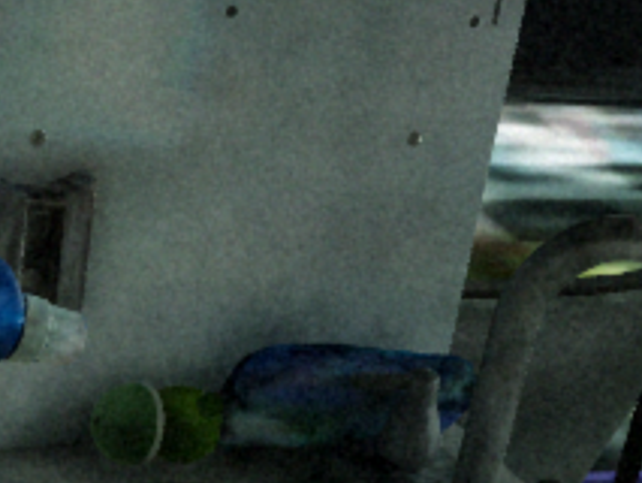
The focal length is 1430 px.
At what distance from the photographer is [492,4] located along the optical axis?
0.69 m

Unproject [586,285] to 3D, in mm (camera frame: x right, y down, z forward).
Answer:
(286, 48, 1594)

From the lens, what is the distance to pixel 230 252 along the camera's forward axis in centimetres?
67.5

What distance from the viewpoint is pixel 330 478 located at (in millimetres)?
684

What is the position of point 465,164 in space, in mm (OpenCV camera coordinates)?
(71, -38, 721)

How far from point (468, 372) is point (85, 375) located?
0.18 meters

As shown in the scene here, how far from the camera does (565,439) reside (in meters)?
1.71

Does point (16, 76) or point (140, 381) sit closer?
point (16, 76)

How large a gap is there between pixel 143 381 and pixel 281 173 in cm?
12.0

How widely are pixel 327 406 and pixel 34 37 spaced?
225mm

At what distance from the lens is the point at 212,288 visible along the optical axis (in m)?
0.68

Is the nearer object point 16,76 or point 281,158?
point 16,76

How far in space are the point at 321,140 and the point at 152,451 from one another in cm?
16.5

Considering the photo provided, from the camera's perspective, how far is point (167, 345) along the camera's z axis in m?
0.68

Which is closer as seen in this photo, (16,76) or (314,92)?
(16,76)

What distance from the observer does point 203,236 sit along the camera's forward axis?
2.179ft

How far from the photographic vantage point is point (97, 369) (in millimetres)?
665
